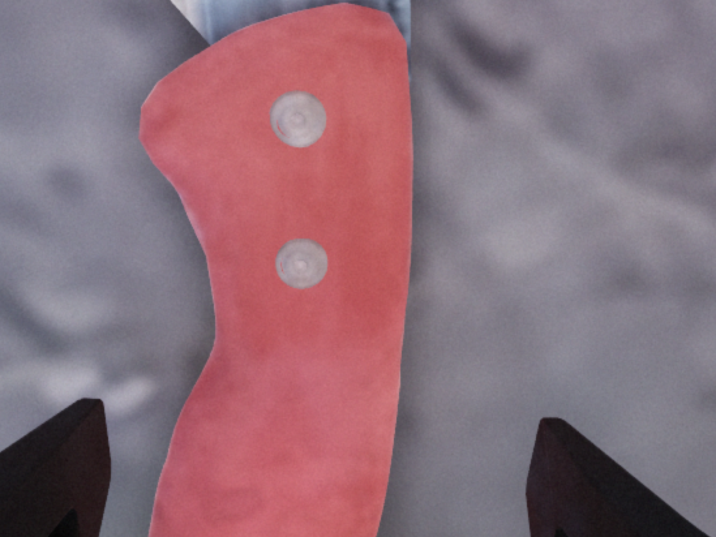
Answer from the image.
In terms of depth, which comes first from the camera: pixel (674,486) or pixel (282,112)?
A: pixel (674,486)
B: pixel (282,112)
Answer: B
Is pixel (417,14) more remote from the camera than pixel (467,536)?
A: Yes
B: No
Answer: B
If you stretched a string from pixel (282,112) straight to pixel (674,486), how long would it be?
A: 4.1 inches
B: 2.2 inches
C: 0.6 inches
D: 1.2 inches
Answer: A
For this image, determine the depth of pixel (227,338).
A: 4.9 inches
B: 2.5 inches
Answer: A
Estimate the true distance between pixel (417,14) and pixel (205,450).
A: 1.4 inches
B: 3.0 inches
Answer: B
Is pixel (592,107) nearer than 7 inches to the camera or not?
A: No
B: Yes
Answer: B
